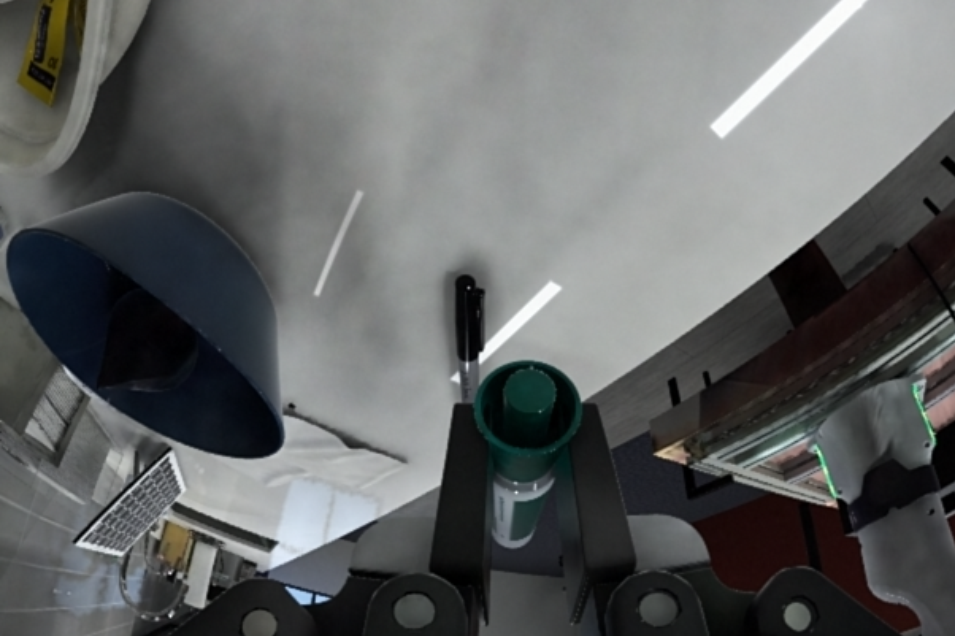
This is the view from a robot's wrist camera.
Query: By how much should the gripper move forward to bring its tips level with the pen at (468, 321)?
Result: ~4.0 in
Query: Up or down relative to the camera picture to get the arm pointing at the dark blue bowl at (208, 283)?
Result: Up
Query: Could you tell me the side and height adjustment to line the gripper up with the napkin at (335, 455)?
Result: Left 6.2 in, then down 8.0 in
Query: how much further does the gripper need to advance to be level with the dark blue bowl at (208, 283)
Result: ~2.2 in
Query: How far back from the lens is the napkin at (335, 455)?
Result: ~13.5 in
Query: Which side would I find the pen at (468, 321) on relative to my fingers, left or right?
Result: Left
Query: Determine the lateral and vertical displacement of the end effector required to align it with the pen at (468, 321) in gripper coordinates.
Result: Left 0.8 in, then down 1.0 in
